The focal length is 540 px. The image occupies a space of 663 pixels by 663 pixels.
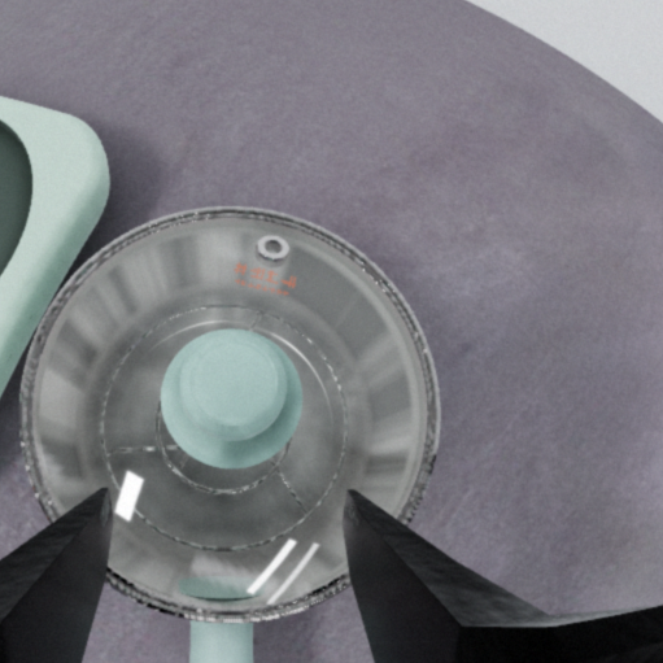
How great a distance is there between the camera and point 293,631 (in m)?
0.26

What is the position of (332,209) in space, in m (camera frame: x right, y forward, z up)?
(0.002, 0.337, 0.078)

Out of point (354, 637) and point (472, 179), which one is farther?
point (472, 179)

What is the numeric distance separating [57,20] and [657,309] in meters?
0.52

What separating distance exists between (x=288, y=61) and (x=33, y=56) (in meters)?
0.19

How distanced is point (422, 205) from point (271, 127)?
11.2cm

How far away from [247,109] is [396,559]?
1.080ft

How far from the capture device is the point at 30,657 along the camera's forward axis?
6.5 cm

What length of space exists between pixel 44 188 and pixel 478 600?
26.8cm

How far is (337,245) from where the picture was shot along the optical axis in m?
0.22

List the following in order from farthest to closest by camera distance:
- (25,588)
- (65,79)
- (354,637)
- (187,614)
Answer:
(65,79) → (354,637) → (187,614) → (25,588)

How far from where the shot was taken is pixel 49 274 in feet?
0.80

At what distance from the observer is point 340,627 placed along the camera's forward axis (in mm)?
266

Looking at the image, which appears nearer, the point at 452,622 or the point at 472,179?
the point at 452,622

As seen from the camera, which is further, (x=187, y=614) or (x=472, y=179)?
(x=472, y=179)

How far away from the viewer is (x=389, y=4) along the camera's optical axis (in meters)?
0.41

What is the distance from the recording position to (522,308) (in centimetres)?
34.6

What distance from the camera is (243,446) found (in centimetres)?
17.1

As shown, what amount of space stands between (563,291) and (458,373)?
109mm

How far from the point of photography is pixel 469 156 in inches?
14.72

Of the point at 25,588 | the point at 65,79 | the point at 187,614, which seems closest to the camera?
the point at 25,588

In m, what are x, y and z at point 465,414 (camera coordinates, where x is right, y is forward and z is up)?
(0.081, 0.316, -0.048)

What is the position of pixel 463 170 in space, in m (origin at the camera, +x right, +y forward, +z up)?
(0.096, 0.369, 0.116)
